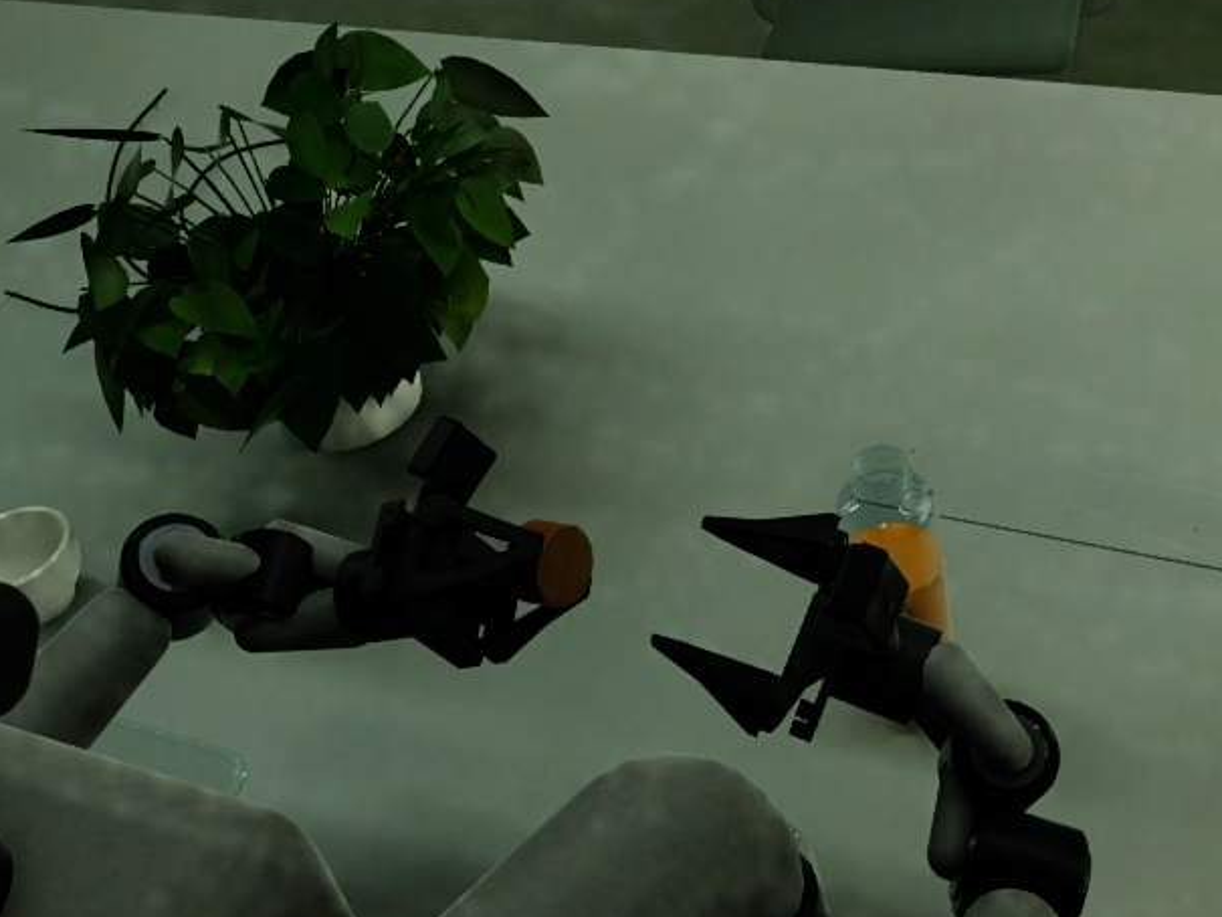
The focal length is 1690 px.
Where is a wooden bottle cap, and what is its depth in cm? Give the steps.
Location: (558, 586)
Opposite edges: (539, 604), (565, 523)
Apparent size = sqrt((565 - 539)^2 + (604 - 523)^2) = 85 px
Physical size ≈ 4.8 cm
Depth = focal length * physical size / apparent size = 1690 * 4.8 / 85 = 95.4 cm
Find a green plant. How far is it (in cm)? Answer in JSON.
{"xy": [261, 352], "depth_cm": 120.2}
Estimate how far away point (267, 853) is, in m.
0.49
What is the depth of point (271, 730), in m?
1.23
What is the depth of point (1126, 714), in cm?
111.9
